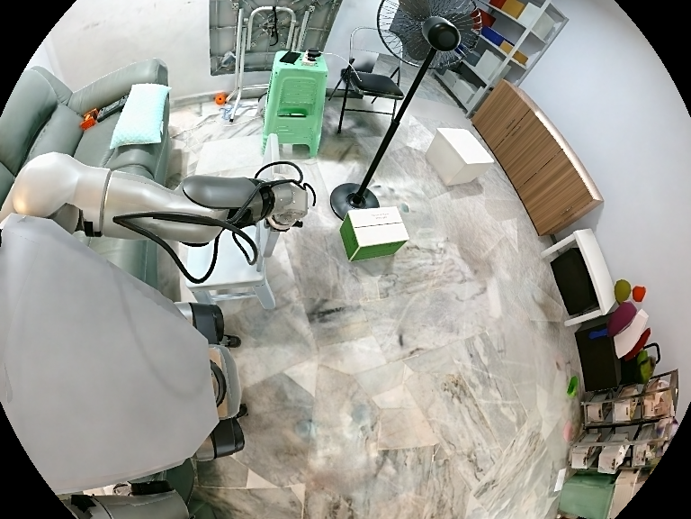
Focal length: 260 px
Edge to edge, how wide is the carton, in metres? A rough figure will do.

0.34 m

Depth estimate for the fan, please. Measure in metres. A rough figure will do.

0.53 m

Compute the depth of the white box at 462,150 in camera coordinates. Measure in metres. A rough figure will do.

1.59 m

